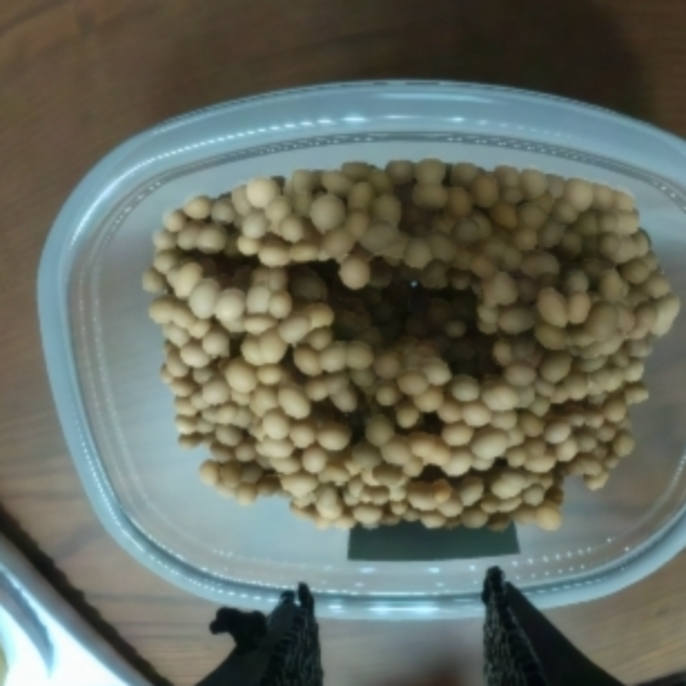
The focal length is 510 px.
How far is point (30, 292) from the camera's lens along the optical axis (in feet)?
0.577

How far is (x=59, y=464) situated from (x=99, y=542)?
0.146 ft

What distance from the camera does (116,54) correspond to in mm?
147

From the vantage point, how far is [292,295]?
12.9 cm

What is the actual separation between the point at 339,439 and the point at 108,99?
139 millimetres

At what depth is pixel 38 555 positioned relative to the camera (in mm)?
221

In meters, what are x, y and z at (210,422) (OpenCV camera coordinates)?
(-0.038, 0.022, 0.140)

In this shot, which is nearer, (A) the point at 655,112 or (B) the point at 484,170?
(B) the point at 484,170

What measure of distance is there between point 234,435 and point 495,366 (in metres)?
0.074

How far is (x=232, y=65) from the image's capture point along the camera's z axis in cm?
14.8

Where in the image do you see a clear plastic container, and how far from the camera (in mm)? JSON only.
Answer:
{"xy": [130, 183], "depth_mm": 88}

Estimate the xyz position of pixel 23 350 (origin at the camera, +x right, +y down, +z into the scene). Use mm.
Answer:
(-132, -2, 184)

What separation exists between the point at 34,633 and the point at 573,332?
274 mm

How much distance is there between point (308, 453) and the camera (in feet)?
0.411

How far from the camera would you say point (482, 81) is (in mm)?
144

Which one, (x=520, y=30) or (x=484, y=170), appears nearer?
(x=484, y=170)

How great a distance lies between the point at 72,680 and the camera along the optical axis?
8.84 inches

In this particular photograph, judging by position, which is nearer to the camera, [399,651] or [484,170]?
[484,170]
